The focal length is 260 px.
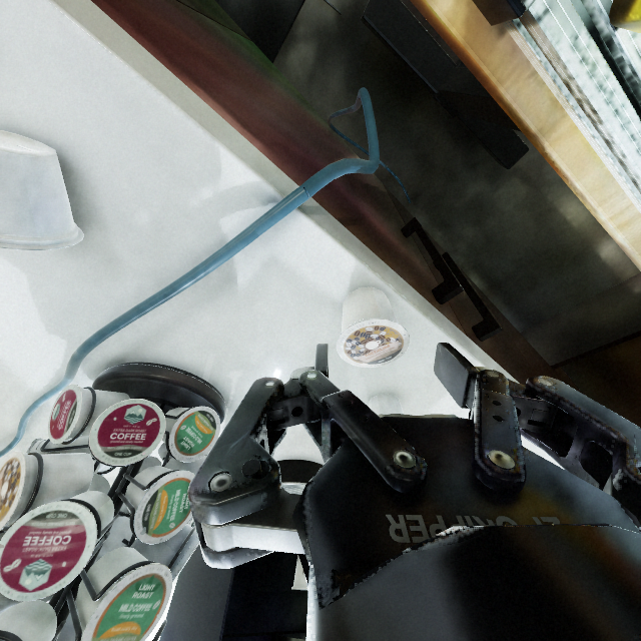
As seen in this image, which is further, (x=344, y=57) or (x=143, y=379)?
(x=344, y=57)

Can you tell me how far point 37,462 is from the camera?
0.191 m

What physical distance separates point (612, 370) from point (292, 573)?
1.876 meters

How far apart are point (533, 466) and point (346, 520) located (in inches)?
2.24

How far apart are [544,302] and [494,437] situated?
164.0 centimetres

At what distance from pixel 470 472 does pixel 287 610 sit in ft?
1.809

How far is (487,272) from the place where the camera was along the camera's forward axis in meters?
1.186

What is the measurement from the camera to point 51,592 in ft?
0.502

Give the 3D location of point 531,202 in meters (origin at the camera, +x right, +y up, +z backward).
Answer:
(0.801, 0.447, -0.974)

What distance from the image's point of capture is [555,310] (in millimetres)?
1336

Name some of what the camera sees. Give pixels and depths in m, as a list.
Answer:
- white coffee pod (368, 331): 0.168 m
- blue cable (153, 299): 0.173 m

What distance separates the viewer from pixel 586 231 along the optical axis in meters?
1.047

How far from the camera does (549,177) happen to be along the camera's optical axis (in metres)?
0.915

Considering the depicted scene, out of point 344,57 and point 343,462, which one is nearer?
point 343,462

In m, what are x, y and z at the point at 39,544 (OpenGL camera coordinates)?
(-0.171, -0.136, -0.156)

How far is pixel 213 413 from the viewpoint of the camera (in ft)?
0.868

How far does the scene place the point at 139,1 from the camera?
214 millimetres

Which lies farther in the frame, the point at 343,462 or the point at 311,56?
the point at 311,56
